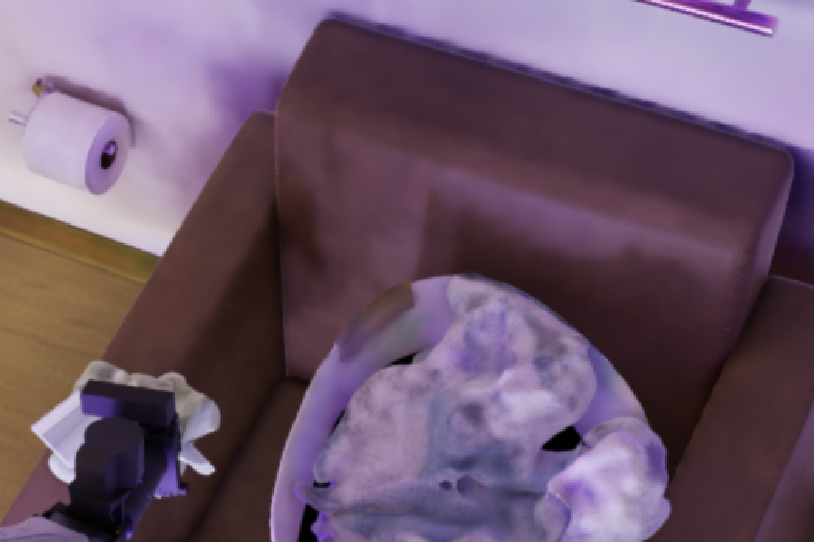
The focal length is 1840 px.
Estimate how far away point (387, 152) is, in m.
2.03
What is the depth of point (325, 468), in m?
1.92
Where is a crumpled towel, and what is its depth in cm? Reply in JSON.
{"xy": [412, 535], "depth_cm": 189.3}
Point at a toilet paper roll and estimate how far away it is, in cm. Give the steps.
Position in the image: (76, 152)
Edges: (26, 125), (125, 160)
Size in pixels = √((125 - 26)² + (160 - 125)²) = 105 px
Physical size ≈ 15.1 cm
Distance = focal length · physical size / size in pixels = 1840 · 15.1 / 105 = 264.6 cm
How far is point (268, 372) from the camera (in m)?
2.35
